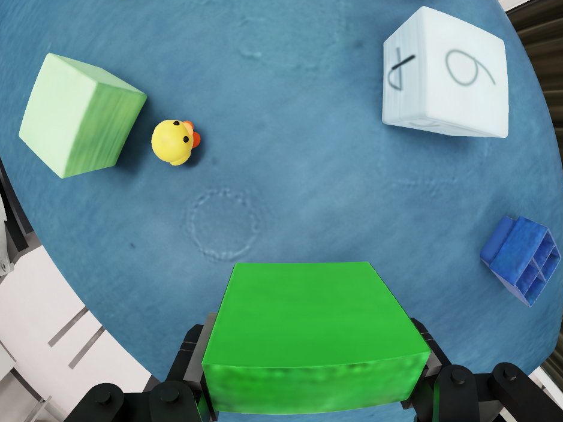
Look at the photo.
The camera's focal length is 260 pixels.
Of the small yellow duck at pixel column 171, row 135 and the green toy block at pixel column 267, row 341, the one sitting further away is the small yellow duck.
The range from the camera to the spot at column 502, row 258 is 17.9 cm.
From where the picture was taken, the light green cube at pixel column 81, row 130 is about 12.6 cm away.
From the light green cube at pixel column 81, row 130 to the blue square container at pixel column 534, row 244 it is 36.1 cm.
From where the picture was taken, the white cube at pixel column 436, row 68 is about 11.1 cm away.
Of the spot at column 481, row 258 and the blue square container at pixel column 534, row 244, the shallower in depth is the blue square container at pixel column 534, row 244.
